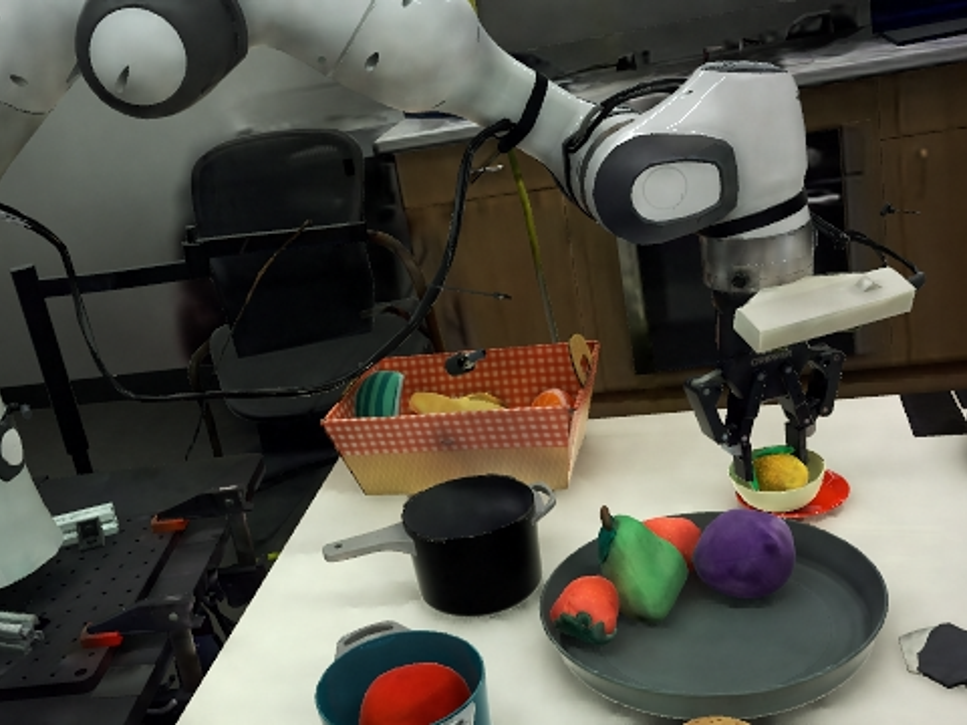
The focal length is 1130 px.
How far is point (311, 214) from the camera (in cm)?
270.1
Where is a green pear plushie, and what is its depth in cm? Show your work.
Pixel: (641, 572)
Opposite edges: (596, 550), (679, 591)
Apparent span = √((679 - 596)² + (591 - 550)²) = 93 px
Actual span ≈ 6.9 cm
Distance = focal length · actual span / apparent span = 1130 · 6.9 / 93 = 83.8 cm
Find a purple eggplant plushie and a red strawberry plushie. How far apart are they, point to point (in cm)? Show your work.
Purple eggplant plushie: at (742, 558), depth ≈ 85.2 cm
Red strawberry plushie: at (597, 595), depth ≈ 84.8 cm
Gap across the image ≈ 11.3 cm
Depth gap = 85.2 - 84.8 = 0.4 cm
Straight-line distance = √(gap across the image² + depth gap²) = √(11.3² + 0.4²) = 11.3 cm
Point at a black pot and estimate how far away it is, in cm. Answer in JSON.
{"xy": [474, 572], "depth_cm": 92.3}
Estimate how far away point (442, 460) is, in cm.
115.2
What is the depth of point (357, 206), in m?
2.69
